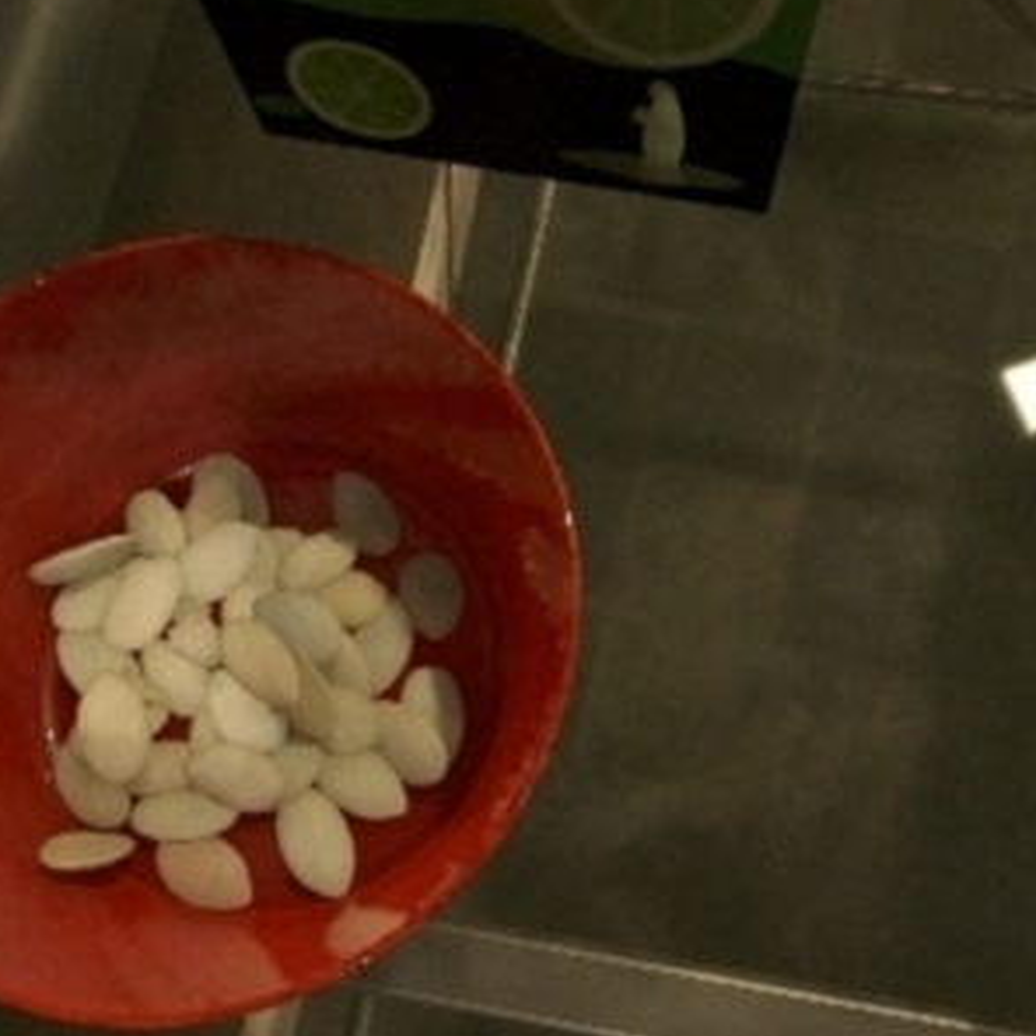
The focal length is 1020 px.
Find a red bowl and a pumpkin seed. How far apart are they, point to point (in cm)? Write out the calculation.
Red bowl: at (127, 400), depth ≈ 18.4 cm
Pumpkin seed: at (103, 743), depth ≈ 18.5 cm
Gap across the image ≈ 6.2 cm
Depth gap = 18.5 − 18.4 = 0.1 cm
Total distance = √(gap across the image² + depth gap²) = √(6.2² + 0.1²) = 6.2 cm
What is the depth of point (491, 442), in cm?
16.5
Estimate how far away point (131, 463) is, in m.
0.196
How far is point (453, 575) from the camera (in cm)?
19.2
